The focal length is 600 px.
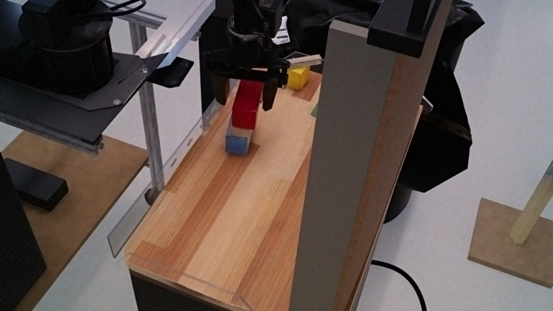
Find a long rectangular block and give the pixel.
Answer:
(317, 60)

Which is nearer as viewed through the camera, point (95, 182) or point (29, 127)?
point (29, 127)

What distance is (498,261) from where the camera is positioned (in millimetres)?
1292

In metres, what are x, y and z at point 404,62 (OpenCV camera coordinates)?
(0.072, -0.052, 0.335)

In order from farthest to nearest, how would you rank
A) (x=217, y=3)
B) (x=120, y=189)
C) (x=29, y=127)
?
(x=120, y=189) → (x=217, y=3) → (x=29, y=127)

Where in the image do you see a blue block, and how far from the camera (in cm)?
[234,142], 73.5 cm

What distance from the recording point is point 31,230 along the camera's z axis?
95.3 cm

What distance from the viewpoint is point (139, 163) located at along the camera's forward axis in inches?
48.09

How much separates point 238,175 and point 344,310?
213 millimetres

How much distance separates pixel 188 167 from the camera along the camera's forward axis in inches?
28.83

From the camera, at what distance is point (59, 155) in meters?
1.223

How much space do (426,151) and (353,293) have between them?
56.1cm

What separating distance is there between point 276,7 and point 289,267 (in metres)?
0.274

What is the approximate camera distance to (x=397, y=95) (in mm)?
360

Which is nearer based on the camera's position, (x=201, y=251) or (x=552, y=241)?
(x=201, y=251)

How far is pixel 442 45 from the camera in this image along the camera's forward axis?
3.270 ft

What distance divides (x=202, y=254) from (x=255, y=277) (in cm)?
6.4

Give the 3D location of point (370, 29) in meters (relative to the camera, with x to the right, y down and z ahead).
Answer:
(0.051, -0.068, 0.323)

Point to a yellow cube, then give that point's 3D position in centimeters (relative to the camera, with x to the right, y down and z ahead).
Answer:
(300, 77), at (3.3, -10.8, 82.4)

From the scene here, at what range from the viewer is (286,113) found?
31.83 inches
